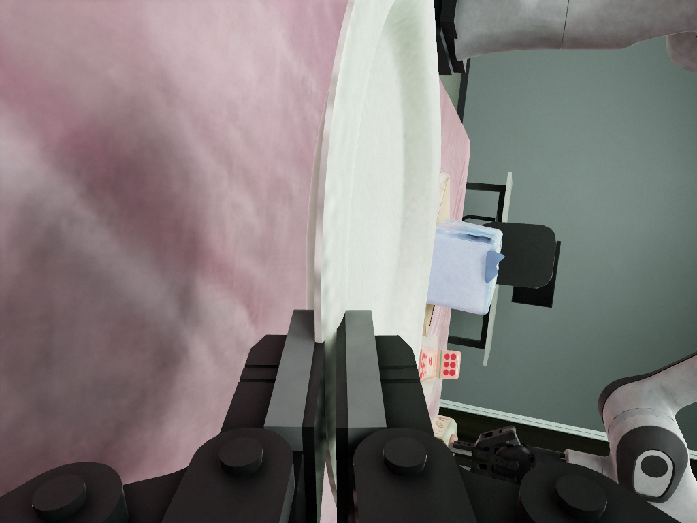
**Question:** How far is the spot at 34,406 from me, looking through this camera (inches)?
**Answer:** About 6.1 inches

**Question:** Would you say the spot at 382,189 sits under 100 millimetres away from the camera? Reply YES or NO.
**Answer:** NO

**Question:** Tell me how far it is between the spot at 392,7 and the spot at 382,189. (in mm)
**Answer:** About 64 millimetres

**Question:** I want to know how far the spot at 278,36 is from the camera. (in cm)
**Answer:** About 26.7 centimetres

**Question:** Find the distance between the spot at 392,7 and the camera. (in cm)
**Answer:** About 15.3 centimetres

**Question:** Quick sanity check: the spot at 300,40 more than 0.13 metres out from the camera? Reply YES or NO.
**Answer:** YES

